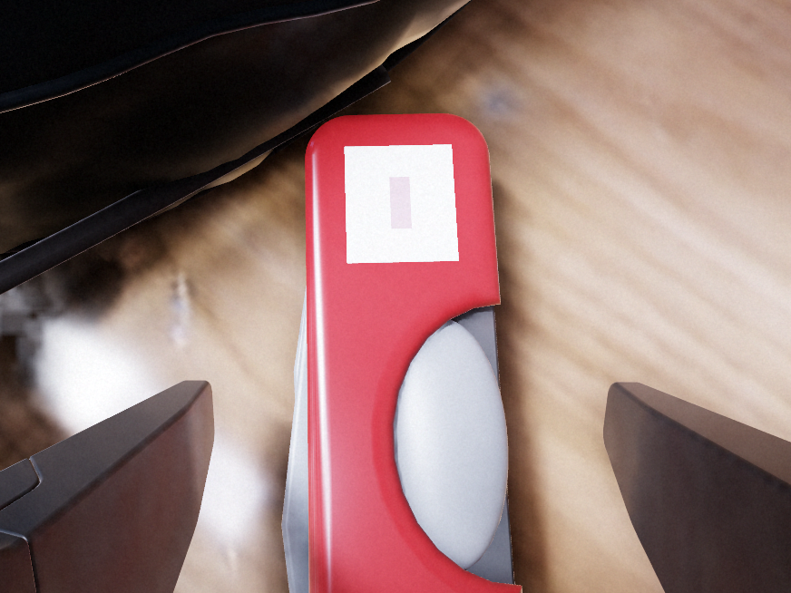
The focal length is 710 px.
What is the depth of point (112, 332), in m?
0.133
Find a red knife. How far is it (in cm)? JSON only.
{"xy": [360, 558], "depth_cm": 10.2}
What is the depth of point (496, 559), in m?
0.106
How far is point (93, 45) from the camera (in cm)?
8.6
